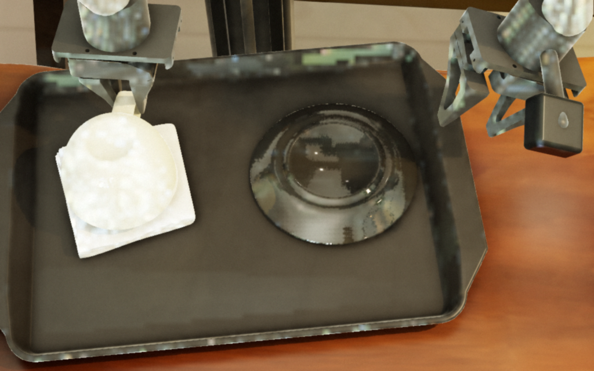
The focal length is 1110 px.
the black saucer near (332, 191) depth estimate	999 millimetres
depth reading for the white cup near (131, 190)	948 millimetres
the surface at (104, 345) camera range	948 millimetres
